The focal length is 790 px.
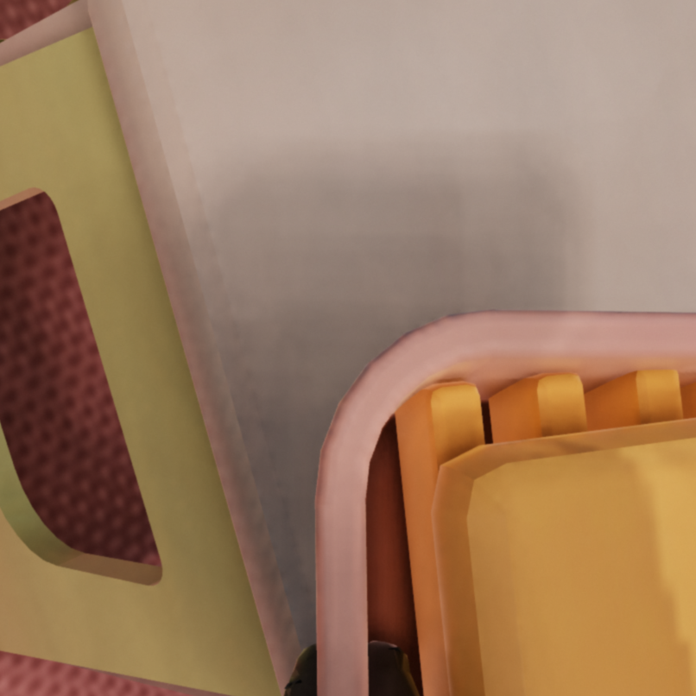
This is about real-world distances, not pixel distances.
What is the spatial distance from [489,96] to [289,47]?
56 mm

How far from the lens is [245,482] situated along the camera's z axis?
14.4cm

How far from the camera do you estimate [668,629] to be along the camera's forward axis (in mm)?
84

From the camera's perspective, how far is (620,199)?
0.217 meters

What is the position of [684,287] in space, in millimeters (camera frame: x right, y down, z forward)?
(99, -18, 236)

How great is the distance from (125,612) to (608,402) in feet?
0.513

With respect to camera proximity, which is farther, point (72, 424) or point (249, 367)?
point (72, 424)

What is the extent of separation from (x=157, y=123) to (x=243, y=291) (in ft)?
0.106

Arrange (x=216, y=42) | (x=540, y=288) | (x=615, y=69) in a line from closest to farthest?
(x=216, y=42)
(x=540, y=288)
(x=615, y=69)

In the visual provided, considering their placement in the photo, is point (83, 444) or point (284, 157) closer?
point (284, 157)

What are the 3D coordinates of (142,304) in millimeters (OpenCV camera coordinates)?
(-43, -9, 164)

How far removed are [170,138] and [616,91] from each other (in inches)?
5.42

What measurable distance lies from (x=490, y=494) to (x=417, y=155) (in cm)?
10.6

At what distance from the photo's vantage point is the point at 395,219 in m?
0.165

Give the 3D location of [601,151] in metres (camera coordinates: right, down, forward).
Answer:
(0.067, -0.052, 0.212)

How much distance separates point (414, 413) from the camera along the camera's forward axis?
9.6 centimetres

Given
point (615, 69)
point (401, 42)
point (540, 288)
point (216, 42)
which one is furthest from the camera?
point (615, 69)

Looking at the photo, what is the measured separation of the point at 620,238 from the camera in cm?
21.6

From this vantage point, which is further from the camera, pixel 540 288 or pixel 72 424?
pixel 72 424

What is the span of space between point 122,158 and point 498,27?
3.75 inches

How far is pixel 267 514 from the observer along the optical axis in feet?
0.472

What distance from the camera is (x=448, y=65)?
17.7cm

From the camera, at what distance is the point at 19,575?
0.260 m
